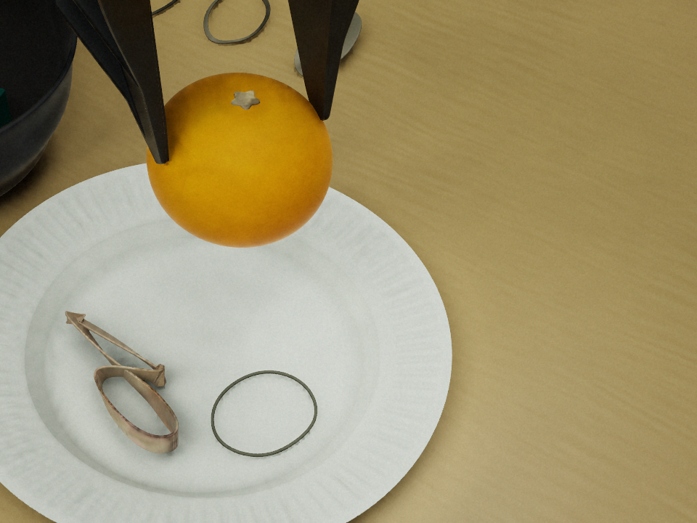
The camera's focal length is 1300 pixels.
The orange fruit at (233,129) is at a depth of 499 mm.
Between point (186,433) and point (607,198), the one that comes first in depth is point (186,433).
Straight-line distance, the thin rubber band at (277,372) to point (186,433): 52 mm.
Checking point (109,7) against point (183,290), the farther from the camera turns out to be point (183,290).
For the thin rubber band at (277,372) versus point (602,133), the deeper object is point (602,133).
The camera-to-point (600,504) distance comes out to 572 mm.
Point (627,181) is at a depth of 700 mm.
